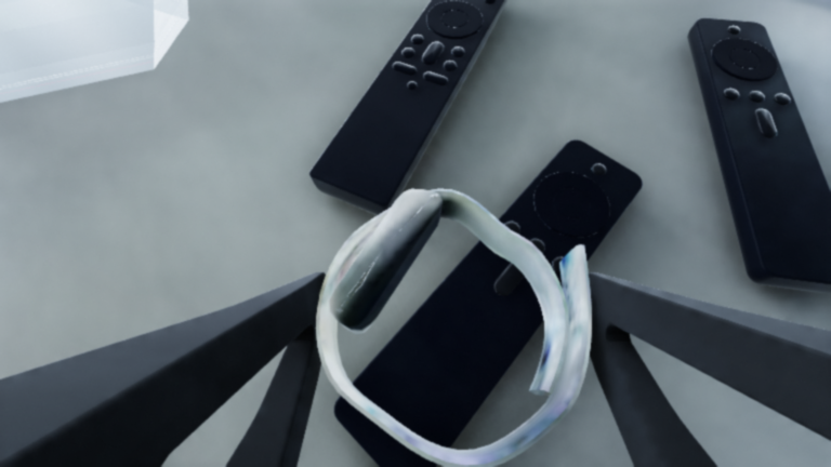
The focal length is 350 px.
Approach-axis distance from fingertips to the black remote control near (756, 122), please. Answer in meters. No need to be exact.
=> 0.09 meters
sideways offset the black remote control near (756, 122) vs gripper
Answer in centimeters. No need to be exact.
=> right by 15 centimeters
